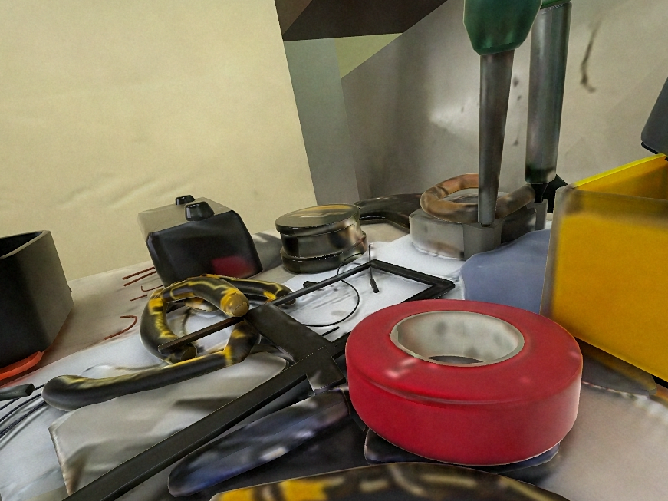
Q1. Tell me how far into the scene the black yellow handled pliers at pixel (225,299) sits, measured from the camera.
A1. approximately 16.9 cm

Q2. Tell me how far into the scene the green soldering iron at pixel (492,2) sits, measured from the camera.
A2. approximately 11.9 cm

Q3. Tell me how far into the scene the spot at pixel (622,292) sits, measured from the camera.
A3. approximately 8.0 cm

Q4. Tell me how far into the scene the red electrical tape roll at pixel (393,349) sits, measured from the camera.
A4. approximately 9.3 cm

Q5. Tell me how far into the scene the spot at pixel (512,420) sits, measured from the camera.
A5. approximately 6.3 cm

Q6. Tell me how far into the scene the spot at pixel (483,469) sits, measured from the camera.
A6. approximately 7.2 cm

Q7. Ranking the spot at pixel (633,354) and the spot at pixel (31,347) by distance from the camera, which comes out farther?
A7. the spot at pixel (31,347)

